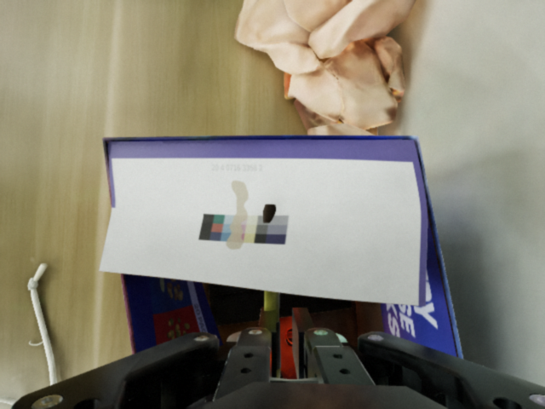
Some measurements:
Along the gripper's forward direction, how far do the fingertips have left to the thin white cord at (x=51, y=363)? approximately 21.6 cm
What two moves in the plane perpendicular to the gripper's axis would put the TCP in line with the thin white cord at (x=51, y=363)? left: 25.6 cm and down: 11.1 cm
